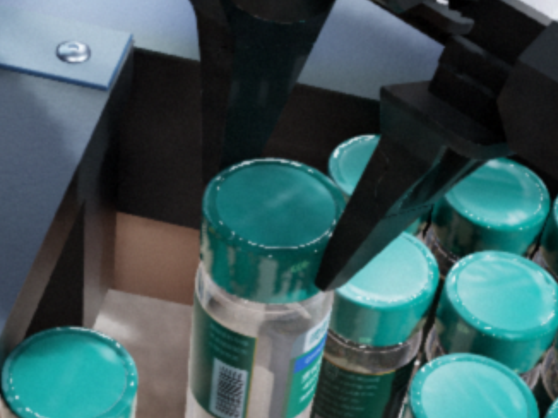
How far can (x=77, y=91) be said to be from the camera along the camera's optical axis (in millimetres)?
443

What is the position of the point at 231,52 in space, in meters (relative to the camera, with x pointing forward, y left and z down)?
(0.332, 0.013, -0.043)

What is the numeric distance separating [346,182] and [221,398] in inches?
4.19

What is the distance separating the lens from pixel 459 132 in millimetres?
278

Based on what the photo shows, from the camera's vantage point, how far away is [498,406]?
1.228 feet

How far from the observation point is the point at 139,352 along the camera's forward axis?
0.528 m

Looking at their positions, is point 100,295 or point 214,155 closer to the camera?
point 214,155

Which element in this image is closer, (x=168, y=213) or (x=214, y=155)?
(x=214, y=155)

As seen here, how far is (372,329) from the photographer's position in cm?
40.6

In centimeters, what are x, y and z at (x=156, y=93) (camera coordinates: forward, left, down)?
(48.8, 4.9, -4.6)

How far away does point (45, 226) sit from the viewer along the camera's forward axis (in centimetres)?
39.1

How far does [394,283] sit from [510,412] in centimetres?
6.1

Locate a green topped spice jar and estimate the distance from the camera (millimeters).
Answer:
(279, 240), 331 millimeters

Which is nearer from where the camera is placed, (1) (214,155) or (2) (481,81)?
(2) (481,81)

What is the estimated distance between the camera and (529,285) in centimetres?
41.4

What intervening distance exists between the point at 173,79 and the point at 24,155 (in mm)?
87

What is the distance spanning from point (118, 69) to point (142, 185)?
0.080m

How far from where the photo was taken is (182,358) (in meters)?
0.528
